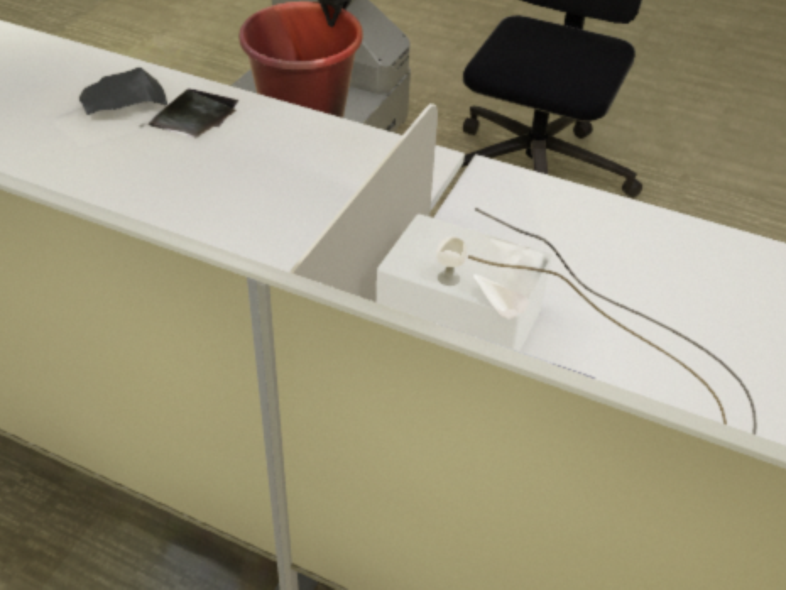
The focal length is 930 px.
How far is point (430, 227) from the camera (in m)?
1.60
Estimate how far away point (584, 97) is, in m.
2.74
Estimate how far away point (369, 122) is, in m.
3.05
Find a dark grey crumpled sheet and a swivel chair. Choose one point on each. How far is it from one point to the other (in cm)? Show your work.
Dark grey crumpled sheet: at (144, 85), depth: about 213.4 cm
Swivel chair: at (511, 71), depth: about 283.3 cm
Difference in the image plane: about 96.3 cm
Depth difference = 283.3 - 213.4 = 69.9 cm
Total distance = sqrt(difference in the image plane^2 + depth difference^2) = sqrt(96.3^2 + 69.9^2) = 119.0 cm
